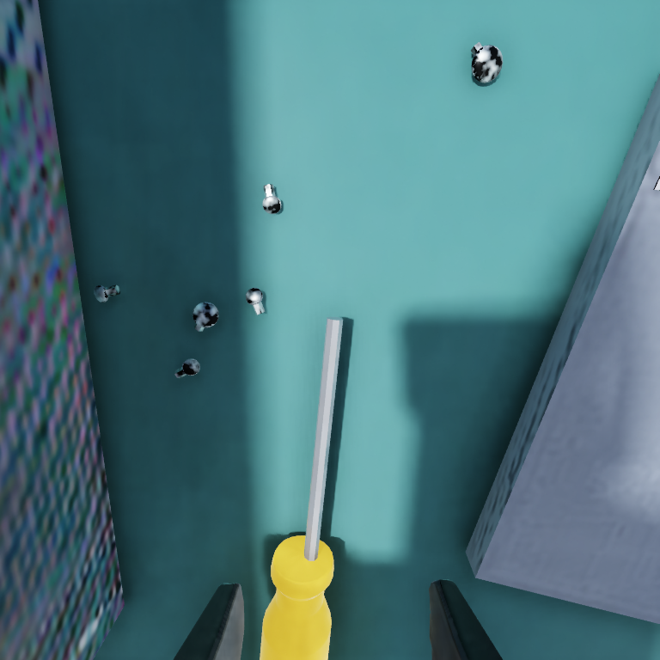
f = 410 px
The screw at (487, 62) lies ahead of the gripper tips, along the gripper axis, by 3.9 centimeters.
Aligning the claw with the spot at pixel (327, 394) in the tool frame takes 0.2 centimeters to the left and 4.5 centimeters up.
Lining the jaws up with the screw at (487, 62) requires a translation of 3.1 centimeters to the right and 11.4 centimeters up.
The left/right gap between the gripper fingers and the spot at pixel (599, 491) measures 6.5 centimeters to the right.
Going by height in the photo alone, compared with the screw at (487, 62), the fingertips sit lower.
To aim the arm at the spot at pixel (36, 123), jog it 6.4 centimeters to the left and 10.3 centimeters up.
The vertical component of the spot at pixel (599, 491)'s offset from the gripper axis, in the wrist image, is 2.1 centimeters up.
